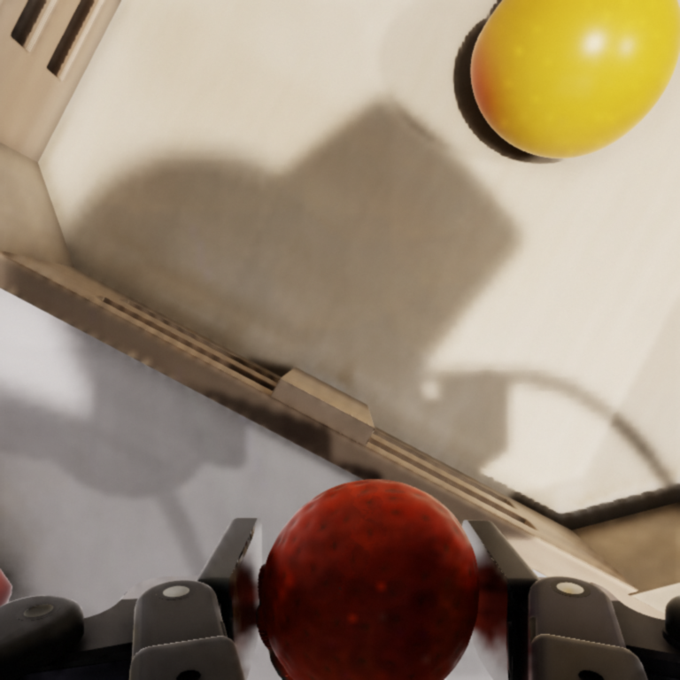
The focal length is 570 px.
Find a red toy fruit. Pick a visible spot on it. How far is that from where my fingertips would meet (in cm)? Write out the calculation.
Where the fingertips would meet: pixel (361, 560), depth: about 13.5 cm
Red toy fruit: pixel (405, 567), depth: about 9.5 cm
Forward = object depth - fingertip depth = 9.5 - 13.5 = -4.0 cm
Right of the fingertips: about 0.6 cm
Down from the fingertips: about -1.4 cm
Distance = sqrt(forward^2 + right^2 + down^2) = sqrt((-4.0)^2 + 0.6^2 + (-1.4)^2) = 4.3 cm
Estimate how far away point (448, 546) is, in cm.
9.9
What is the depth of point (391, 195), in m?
0.204
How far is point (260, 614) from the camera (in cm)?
11.6
